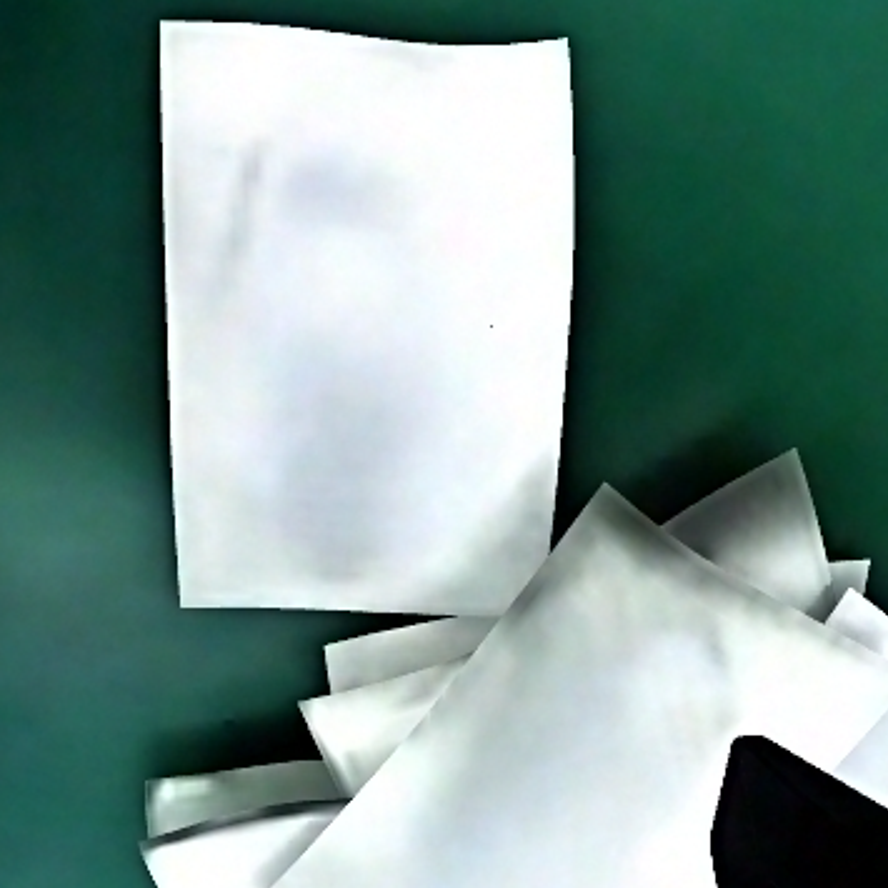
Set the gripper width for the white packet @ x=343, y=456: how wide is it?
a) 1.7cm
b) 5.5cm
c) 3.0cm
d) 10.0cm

b)

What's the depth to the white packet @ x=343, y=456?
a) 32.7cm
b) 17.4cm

b)

